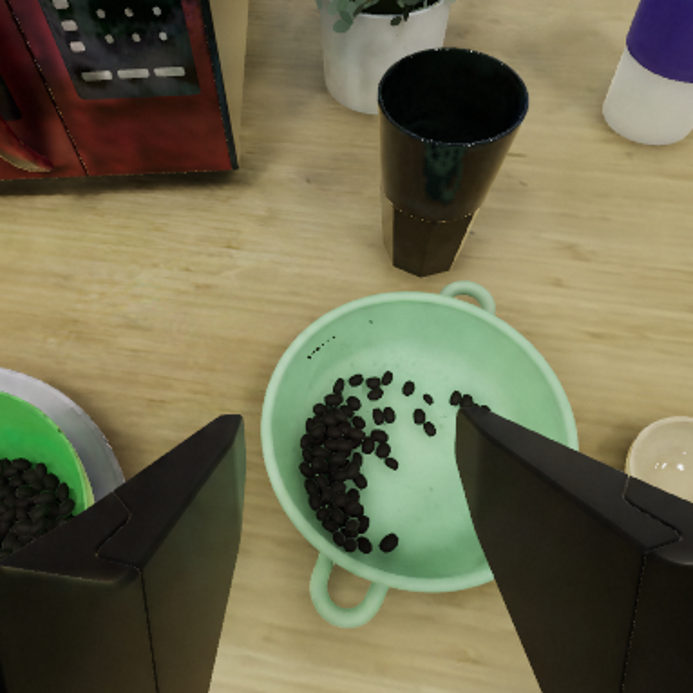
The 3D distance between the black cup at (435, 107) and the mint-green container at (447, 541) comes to 25 centimetres.
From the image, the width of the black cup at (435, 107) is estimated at 7 centimetres.
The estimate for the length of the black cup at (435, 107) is 13 centimetres.
